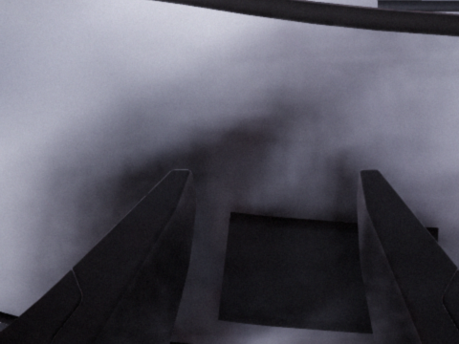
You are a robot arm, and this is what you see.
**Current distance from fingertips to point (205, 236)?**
Measured from the fingertips, point (205, 236) is 39 millimeters away.

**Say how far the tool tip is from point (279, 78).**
Point (279, 78) is located 41 millimeters from the end effector's fingertips.

